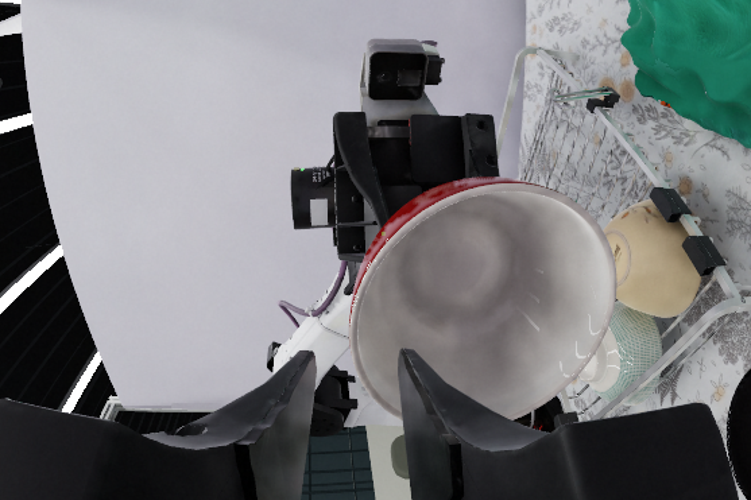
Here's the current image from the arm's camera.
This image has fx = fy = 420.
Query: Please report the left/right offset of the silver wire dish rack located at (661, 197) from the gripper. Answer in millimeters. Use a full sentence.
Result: The arm's lateral step to align the jaws with the silver wire dish rack located at (661, 197) is 246 mm to the right.
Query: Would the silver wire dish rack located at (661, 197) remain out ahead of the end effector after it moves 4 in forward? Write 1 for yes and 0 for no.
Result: 1
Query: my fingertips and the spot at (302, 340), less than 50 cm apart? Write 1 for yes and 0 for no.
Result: 1
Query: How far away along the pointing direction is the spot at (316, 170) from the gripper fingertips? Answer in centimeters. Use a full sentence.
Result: The along-axis distance from the fingertips to the spot at (316, 170) works out to 24.0 cm.
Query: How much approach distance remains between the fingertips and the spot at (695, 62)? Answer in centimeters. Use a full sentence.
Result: Counting only the direction the gripper points, the spot at (695, 62) is ahead of the jaw tips by 20.4 cm.
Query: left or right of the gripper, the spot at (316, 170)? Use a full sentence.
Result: The spot at (316, 170) is positioned to the gripper's left.
